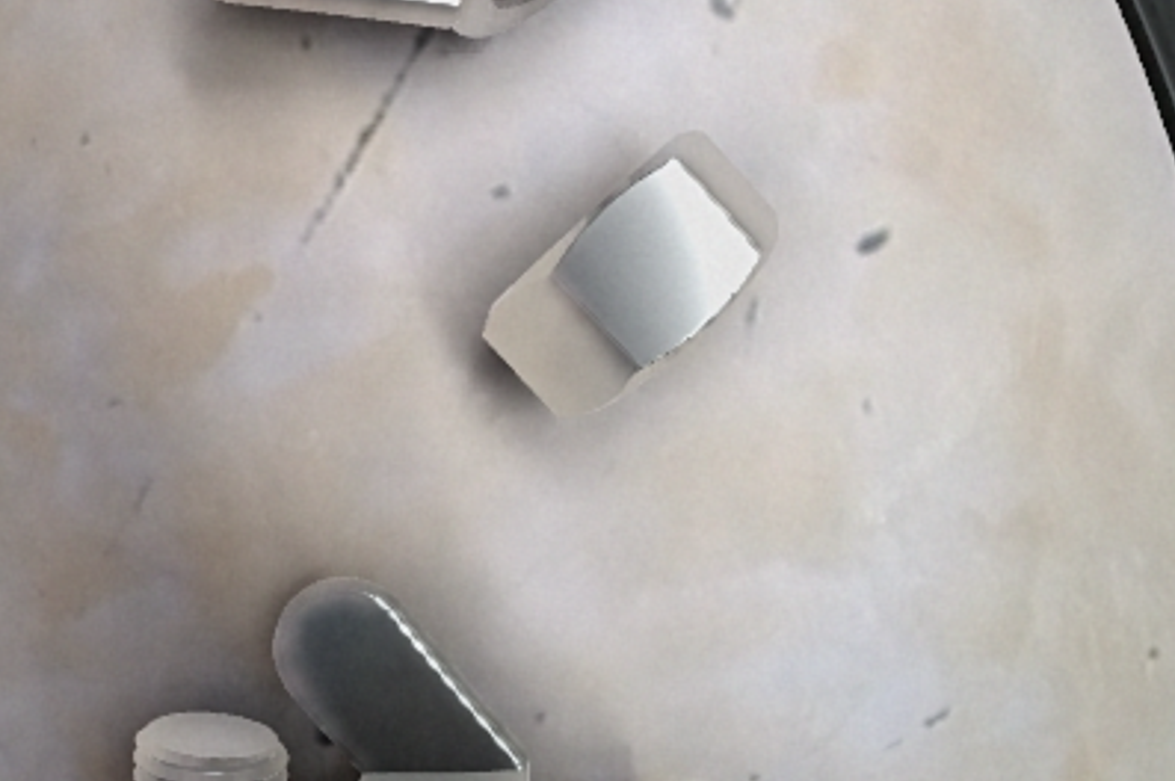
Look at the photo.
[INFO] width of the silver nut at (640, 303) (cm): 1.2
[INFO] longest side of the silver nut at (640, 303) (cm): 2.5
[INFO] depth reading for the silver nut at (640, 303) (cm): 6.8
